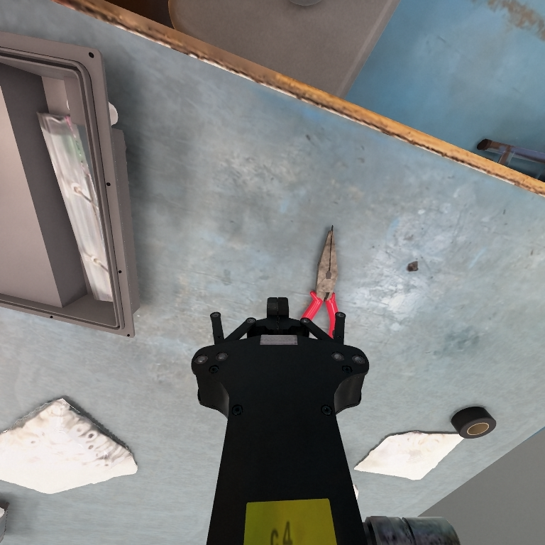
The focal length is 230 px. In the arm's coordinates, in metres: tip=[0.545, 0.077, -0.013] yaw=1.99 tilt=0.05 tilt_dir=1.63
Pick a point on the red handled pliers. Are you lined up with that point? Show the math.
Red handled pliers: pixel (326, 280)
Going straight down, the gripper lands at: (272, 265)
Gap right in the picture ≈ 0.058 m
Gap up in the picture ≈ -0.016 m
Picture right, in the arm's axes = (cos(yaw), sin(yaw)) = (cos(1.99), sin(1.99)) = (-0.407, 0.913)
Picture up, in the arm's axes = (-sin(yaw), cos(yaw)) = (-0.913, -0.407)
Move = gap right · picture right + gap up · picture up = 0.058 · (-0.407, 0.913) + (-0.016) · (-0.913, -0.407) = (-0.009, 0.059) m
Goal = tip + move = (0.545, 0.077) + (-0.009, 0.059) = (0.536, 0.136) m
Distance to move = √((-0.009)² + 0.059²) = 0.060 m
Lined up (within 0.02 m)? 0.060 ≥ 0.02, so no
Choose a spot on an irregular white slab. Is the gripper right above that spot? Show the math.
Irregular white slab: pixel (84, 453)
Going straight down, the gripper lands at: (272, 265)
Gap right in the picture ≈ -0.288 m
Gap up in the picture ≈ -0.295 m
Picture right, in the arm's axes = (cos(yaw), sin(yaw)) = (cos(1.99), sin(1.99)) = (-0.407, 0.913)
Picture up, in the arm's axes = (-sin(yaw), cos(yaw)) = (-0.913, -0.407)
Move = gap right · picture right + gap up · picture up = -0.288 · (-0.407, 0.913) + (-0.295) · (-0.913, -0.407) = (0.387, -0.143) m
Goal = tip + move = (0.545, 0.077) + (0.387, -0.143) = (0.932, -0.066) m
Distance to move = √(0.387² + (-0.143)²) = 0.413 m
Lined up (within 0.02 m)? 0.413 ≥ 0.02, so no
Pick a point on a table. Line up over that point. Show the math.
Table: pixel (167, 38)
Going straight down, the gripper lands at: (272, 265)
Gap right in the picture ≈ -0.078 m
Gap up in the picture ≈ 0.181 m
Picture right, in the arm's axes = (cos(yaw), sin(yaw)) = (cos(1.99), sin(1.99)) = (-0.407, 0.913)
Picture up, in the arm's axes = (-sin(yaw), cos(yaw)) = (-0.913, -0.407)
Move = gap right · picture right + gap up · picture up = -0.078 · (-0.407, 0.913) + 0.181 · (-0.913, -0.407) = (-0.134, -0.145) m
Goal = tip + move = (0.545, 0.077) + (-0.134, -0.145) = (0.411, -0.068) m
Distance to move = √((-0.134)² + (-0.145)²) = 0.197 m
Lined up already (within 0.02 m)? 0.197 ≥ 0.02, so no
